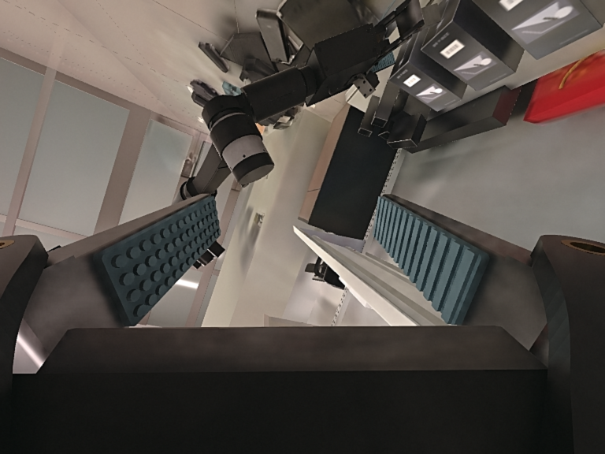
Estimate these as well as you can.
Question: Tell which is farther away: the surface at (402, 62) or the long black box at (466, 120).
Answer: the long black box at (466, 120)

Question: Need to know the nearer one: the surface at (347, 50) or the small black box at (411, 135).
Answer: the surface at (347, 50)

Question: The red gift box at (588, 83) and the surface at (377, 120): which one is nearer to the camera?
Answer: the red gift box at (588, 83)

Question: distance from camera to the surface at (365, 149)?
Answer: 1007 millimetres

